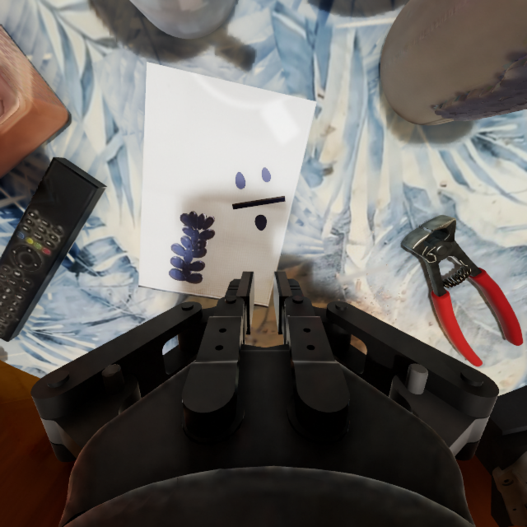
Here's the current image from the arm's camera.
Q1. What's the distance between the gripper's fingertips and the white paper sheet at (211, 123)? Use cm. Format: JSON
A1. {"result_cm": 16.6}

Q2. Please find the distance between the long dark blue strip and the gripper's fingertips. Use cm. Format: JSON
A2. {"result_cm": 11.8}

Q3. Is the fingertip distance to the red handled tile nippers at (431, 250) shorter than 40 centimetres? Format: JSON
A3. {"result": true}

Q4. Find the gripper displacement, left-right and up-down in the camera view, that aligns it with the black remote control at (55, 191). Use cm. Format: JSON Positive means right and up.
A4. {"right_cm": -19.0, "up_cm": 5.3}

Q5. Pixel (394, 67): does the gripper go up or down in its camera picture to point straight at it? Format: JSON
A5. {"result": "up"}

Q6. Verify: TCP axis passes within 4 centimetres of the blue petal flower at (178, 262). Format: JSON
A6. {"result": false}

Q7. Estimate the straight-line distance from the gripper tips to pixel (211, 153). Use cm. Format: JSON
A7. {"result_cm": 15.1}

